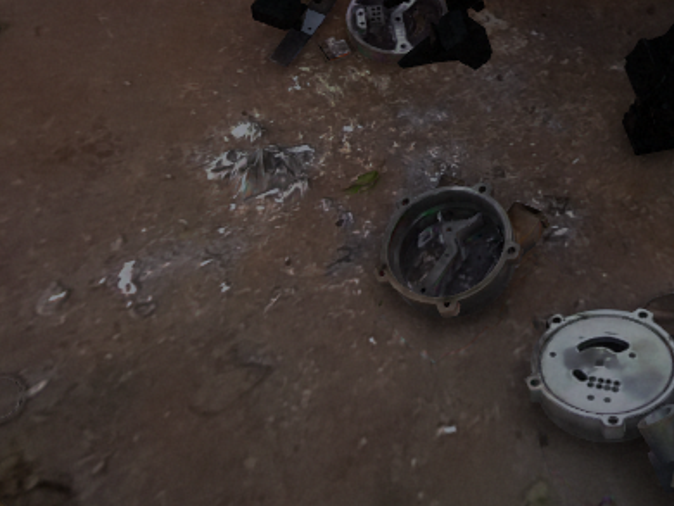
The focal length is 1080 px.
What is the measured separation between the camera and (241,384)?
51.95 inches

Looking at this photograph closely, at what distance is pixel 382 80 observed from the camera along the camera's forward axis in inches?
61.41

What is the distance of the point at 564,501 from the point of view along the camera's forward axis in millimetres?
1221

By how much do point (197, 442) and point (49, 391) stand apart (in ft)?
0.667

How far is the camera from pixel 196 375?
132.9 cm

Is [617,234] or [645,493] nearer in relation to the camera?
[645,493]

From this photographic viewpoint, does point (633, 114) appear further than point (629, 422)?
Yes

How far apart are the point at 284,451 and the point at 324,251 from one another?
28.1 cm

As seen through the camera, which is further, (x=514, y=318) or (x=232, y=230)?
(x=232, y=230)

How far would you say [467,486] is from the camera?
1.237 meters

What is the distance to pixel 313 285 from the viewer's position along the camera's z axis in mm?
1387

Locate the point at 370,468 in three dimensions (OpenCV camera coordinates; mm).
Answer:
(39, 252, 1254)

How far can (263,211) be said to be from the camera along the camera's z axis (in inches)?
57.13

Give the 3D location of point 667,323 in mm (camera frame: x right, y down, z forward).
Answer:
(408, 87, 1332)

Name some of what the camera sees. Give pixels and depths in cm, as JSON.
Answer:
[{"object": "round metal housing", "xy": [431, 251], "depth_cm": 139.0}]

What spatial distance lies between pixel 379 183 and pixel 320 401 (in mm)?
328

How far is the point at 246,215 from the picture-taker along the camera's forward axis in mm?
1451

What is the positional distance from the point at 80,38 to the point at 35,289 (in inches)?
17.12
